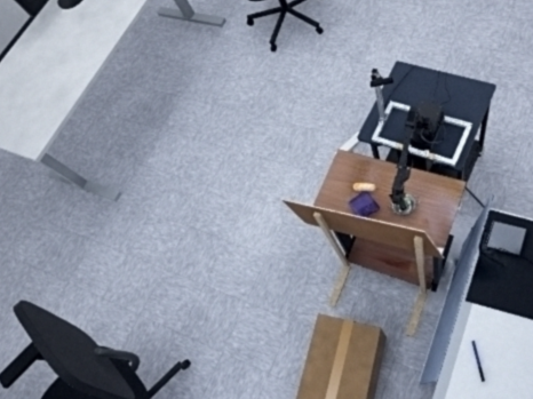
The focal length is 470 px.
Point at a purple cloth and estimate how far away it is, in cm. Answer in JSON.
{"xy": [360, 204], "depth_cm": 202.6}
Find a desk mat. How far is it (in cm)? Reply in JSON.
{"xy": [508, 292], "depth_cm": 175.5}
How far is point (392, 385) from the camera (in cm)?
236.3
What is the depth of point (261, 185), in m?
3.024
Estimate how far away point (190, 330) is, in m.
2.701
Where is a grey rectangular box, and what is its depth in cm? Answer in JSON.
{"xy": [500, 232], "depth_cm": 184.0}
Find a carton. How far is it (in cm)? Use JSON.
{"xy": [352, 375], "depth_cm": 215.5}
